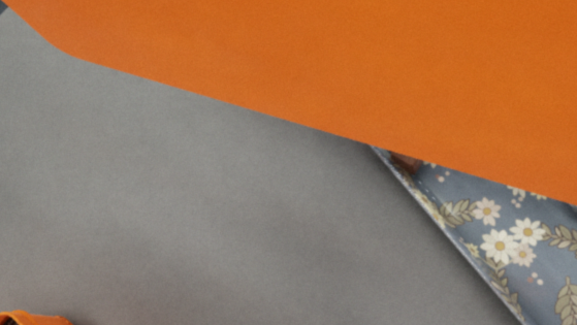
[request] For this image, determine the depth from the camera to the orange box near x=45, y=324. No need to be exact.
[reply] 0.40m
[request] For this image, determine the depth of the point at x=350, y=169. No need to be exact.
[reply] 0.42m
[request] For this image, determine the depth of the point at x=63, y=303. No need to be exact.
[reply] 0.44m
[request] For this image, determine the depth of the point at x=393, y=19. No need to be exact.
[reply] 0.16m
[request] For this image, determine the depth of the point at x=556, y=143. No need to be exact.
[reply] 0.20m
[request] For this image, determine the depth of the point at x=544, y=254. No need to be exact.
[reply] 0.37m
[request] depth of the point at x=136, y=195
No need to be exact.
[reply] 0.46m
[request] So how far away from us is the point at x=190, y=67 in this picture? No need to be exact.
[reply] 0.26m
